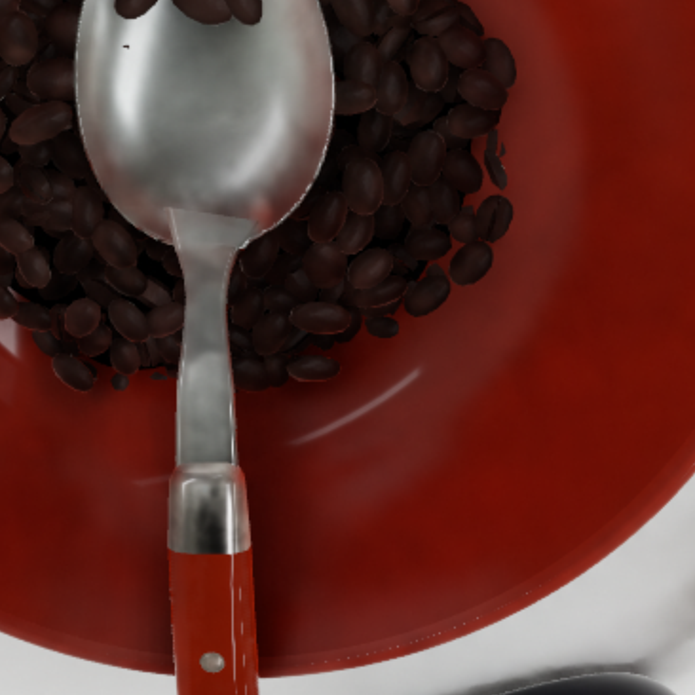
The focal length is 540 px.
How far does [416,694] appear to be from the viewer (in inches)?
8.50

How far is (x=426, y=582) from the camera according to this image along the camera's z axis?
92mm

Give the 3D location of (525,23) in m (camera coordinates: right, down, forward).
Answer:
(0.029, -0.052, 0.074)

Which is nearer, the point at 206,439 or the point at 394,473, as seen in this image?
the point at 206,439

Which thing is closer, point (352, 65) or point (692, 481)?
point (352, 65)

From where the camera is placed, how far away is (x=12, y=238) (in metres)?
0.083

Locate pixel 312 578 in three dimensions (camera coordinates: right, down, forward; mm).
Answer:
(-6, 44, 98)

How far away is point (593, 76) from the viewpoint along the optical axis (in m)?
0.072

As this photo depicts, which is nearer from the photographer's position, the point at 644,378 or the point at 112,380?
the point at 644,378

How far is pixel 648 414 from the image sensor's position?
0.077 metres

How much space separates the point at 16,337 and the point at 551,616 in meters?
0.211

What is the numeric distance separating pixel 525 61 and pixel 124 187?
0.068 meters

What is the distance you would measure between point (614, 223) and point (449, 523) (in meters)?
0.061

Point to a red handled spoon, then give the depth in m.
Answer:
(206,145), 0.085 m

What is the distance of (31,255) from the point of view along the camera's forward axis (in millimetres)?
85

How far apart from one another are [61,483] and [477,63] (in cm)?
10.9

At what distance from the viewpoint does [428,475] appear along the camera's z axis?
102mm

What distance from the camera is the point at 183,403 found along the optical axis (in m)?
0.079
